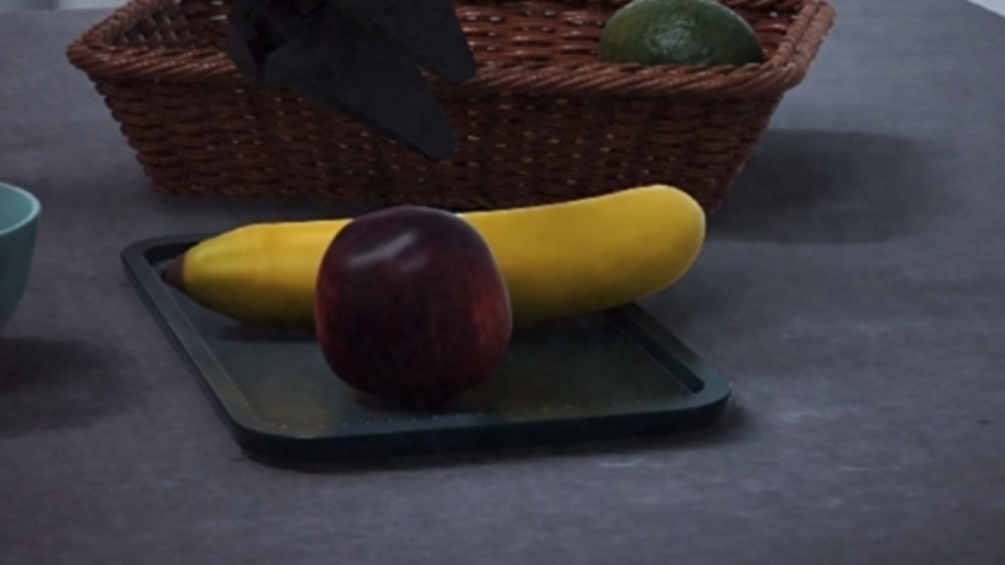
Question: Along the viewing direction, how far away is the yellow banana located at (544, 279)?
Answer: From where the picture was taken, the yellow banana located at (544, 279) is about 1.25 m away.

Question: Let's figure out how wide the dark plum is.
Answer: To fit around the dark plum, the fingers should spread 0.06 m.

